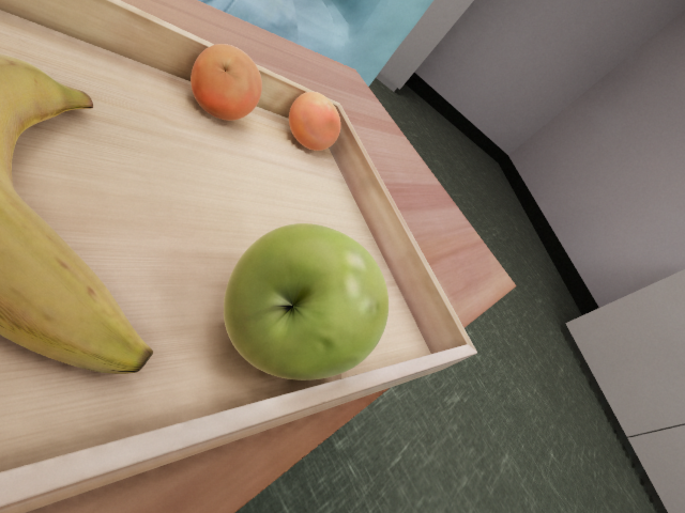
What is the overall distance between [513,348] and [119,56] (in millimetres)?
1636

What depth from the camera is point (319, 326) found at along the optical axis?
148mm

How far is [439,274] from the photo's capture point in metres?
0.395

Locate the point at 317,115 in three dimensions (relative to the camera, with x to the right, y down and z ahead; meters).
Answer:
(-0.023, -0.128, 0.336)

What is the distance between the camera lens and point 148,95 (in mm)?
262

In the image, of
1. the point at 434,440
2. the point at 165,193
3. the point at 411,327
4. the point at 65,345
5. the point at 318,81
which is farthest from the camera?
the point at 434,440

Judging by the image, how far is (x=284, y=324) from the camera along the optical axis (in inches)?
5.96

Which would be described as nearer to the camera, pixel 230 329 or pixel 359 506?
pixel 230 329

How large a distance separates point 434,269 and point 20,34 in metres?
0.373

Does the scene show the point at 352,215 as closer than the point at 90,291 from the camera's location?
No

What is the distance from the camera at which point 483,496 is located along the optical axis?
0.920 meters

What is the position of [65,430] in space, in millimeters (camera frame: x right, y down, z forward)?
(-102, 64, 127)

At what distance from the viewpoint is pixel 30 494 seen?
9.0 cm

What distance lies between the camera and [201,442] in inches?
4.89

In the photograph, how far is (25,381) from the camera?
128 millimetres

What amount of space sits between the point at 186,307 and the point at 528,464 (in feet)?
4.326

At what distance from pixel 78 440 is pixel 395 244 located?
0.847 feet
